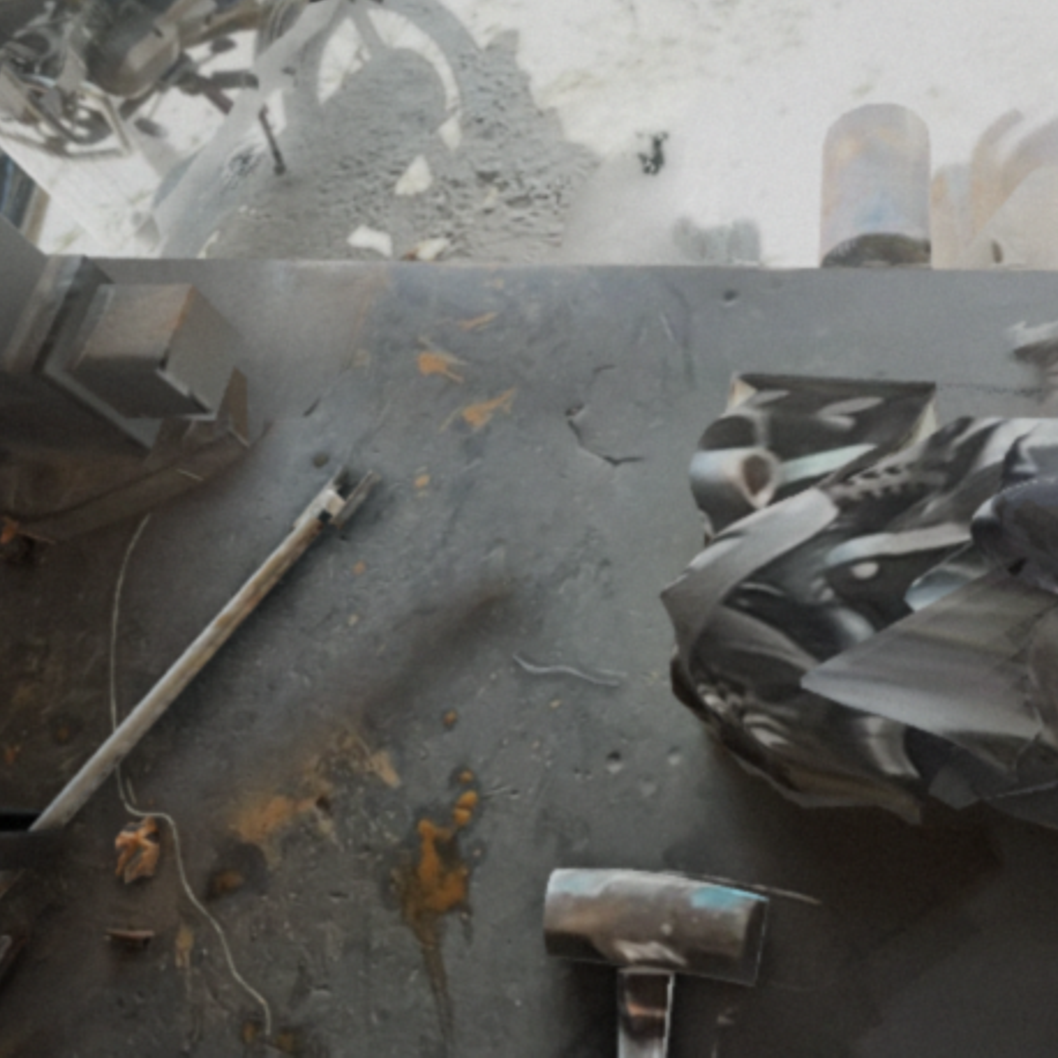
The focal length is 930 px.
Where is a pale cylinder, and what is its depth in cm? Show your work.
Location: (855, 160)
Edges: (820, 184), (930, 184)
Apparent size = 930 − 820 = 110 px
True size ≈ 13.4 cm
Distance from the camera = focal length × true size / apparent size = 930 × 13.4 / 110 = 113.3 cm
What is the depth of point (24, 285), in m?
0.597
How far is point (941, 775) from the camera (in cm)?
45.6
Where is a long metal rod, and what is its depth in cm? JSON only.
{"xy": [183, 673], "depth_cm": 60.2}
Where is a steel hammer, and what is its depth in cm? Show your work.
Location: (638, 932)
Edges: (547, 950), (755, 984)
Apparent size = √((755 − 547)² + (984 − 950)²) = 211 px
True size ≈ 10.6 cm
Distance from the camera = focal length × true size / apparent size = 930 × 10.6 / 211 = 46.7 cm
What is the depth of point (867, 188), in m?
1.116
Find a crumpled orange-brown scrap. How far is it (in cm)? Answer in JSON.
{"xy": [137, 848], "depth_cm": 56.7}
